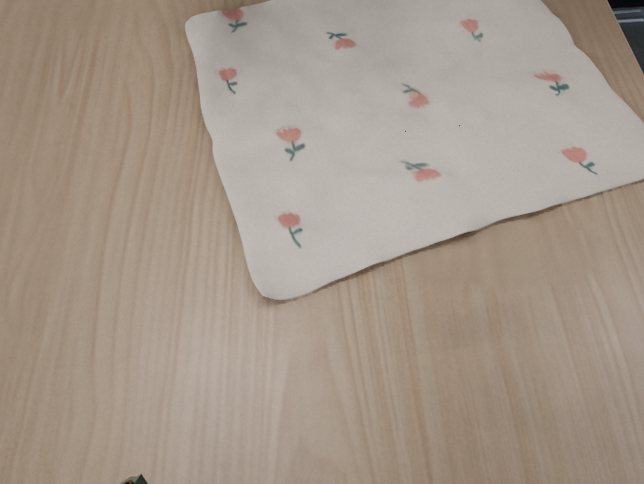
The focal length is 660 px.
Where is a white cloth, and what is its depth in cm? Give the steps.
Pixel: (434, 103)
Endpoints: (216, 166), (573, 44)
Apparent size = sqrt((573 - 216)^2 + (166 - 44)^2) = 377 px
True size: about 27.6 cm
Depth = focal length * true size / apparent size = 660 * 27.6 / 377 = 48.3 cm
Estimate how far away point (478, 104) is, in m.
0.46
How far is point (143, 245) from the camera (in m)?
0.41
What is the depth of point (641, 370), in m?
0.34
